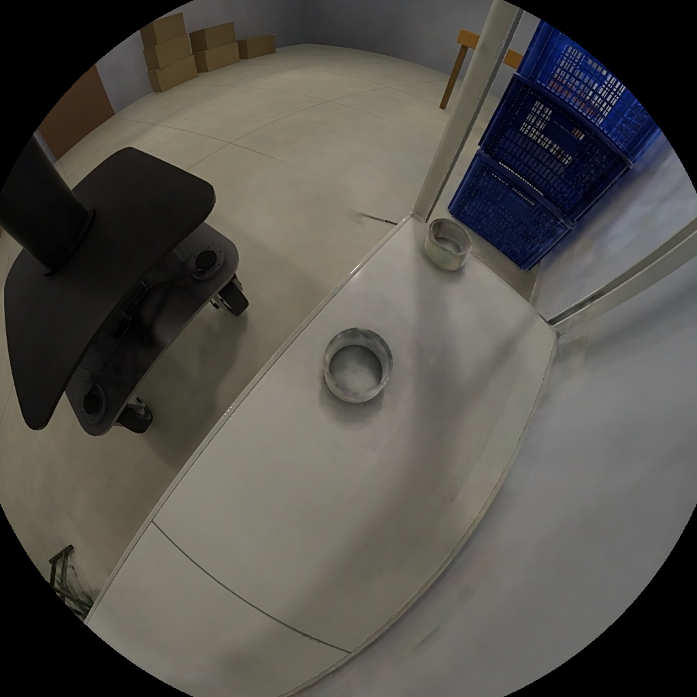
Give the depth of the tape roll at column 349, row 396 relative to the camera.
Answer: 30.6 centimeters
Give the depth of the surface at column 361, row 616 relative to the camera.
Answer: 24.4 centimeters
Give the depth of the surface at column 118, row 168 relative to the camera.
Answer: 37.3 centimeters
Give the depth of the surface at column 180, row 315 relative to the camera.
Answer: 45.7 centimeters
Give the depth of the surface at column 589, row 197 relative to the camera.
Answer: 46.3 centimeters
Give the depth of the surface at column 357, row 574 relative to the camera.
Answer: 26.9 centimeters
